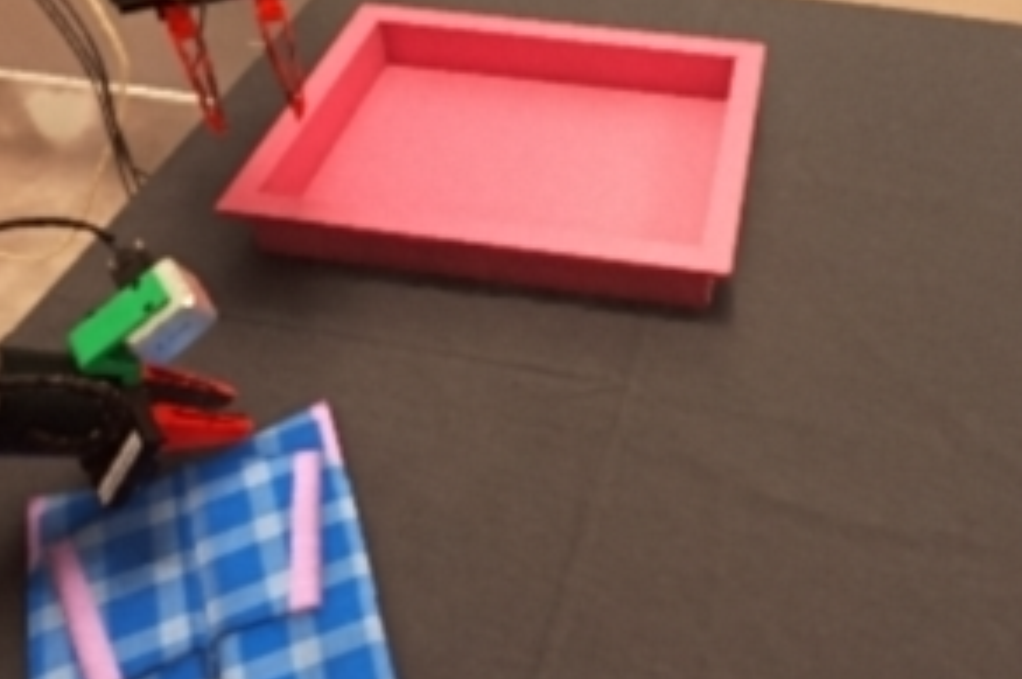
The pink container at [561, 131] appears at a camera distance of 89.3 cm.
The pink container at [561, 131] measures 37.8 cm across.
